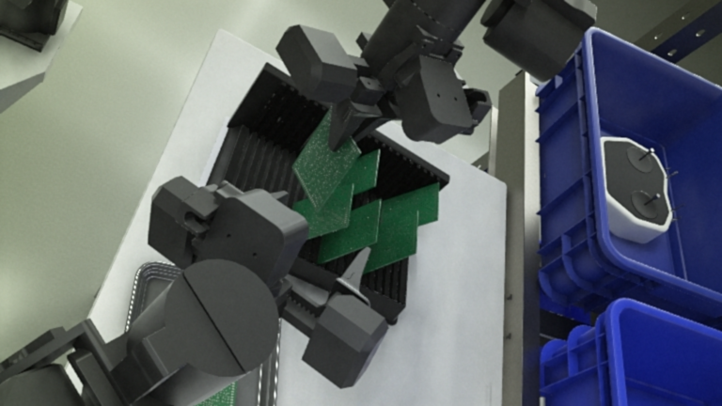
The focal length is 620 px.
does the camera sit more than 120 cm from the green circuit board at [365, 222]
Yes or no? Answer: no
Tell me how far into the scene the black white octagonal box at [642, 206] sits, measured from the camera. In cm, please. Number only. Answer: 95.2
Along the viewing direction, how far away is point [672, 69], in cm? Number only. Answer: 98.5
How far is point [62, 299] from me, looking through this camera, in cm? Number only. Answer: 136.8
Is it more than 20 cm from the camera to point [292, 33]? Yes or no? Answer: yes
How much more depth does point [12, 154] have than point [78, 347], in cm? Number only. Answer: 113.8
